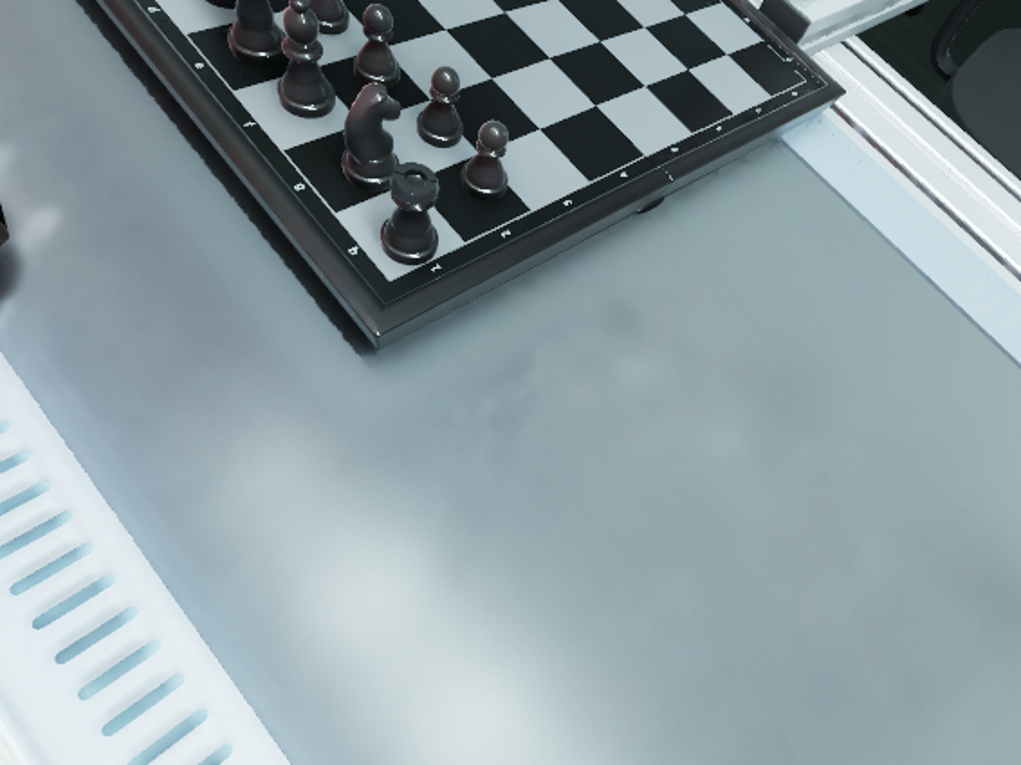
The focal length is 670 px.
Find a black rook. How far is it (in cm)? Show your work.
Pixel: (408, 242)
Opposite edges: (408, 162), (408, 264)
Span in pixels = 264 − 162 = 102 px
Actual span ≈ 3.4 cm
Depth = focal length × actual span ÷ span in pixels = 670 × 3.4 ÷ 102 = 22.3 cm
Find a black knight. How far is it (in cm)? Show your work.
Pixel: (368, 148)
Opposite edges: (371, 83), (371, 191)
Span in pixels = 191 − 83 = 108 px
Actual span ≈ 3.6 cm
Depth = focal length × actual span ÷ span in pixels = 670 × 3.6 ÷ 108 = 22.3 cm
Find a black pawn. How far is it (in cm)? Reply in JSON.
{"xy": [385, 65], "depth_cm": 25.5}
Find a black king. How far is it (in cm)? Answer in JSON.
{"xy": [262, 35], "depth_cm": 24.2}
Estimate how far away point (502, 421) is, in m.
0.233
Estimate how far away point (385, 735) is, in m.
0.181
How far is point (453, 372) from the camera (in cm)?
23.6
